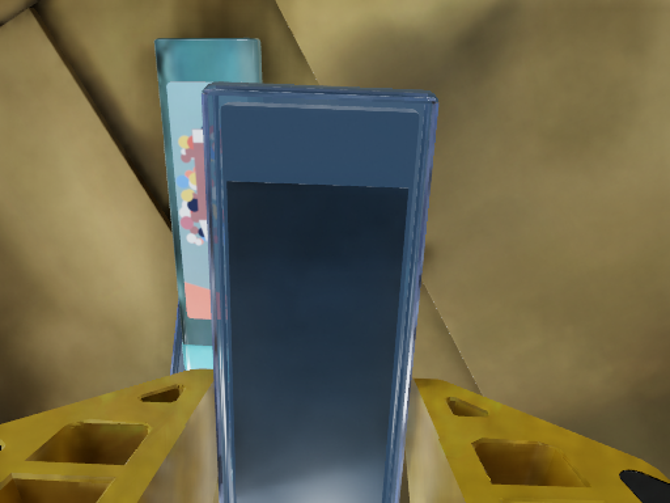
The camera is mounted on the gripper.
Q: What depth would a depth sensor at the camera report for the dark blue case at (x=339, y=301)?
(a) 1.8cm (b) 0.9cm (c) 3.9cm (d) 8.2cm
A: (d) 8.2cm
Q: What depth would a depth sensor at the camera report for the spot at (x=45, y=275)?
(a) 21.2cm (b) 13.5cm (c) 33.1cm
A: (a) 21.2cm
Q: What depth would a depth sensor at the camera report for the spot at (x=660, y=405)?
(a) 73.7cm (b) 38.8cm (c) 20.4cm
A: (c) 20.4cm
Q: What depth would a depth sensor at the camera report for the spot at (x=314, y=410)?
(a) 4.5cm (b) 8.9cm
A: (b) 8.9cm
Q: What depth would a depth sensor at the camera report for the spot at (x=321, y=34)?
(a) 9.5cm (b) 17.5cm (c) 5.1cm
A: (b) 17.5cm
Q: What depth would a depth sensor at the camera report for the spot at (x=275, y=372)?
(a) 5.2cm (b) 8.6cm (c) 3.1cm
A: (b) 8.6cm
